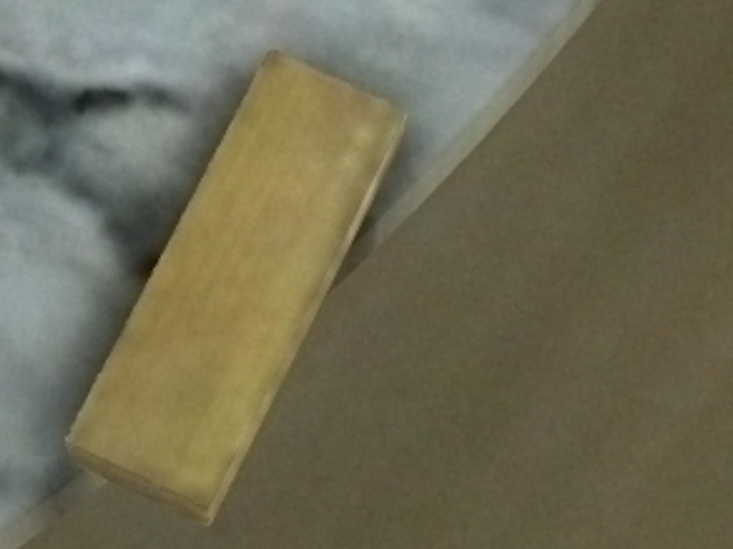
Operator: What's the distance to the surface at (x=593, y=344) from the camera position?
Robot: 124 cm.
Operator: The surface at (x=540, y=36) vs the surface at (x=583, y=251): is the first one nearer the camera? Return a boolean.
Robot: True
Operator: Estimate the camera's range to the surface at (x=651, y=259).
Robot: 125 cm.
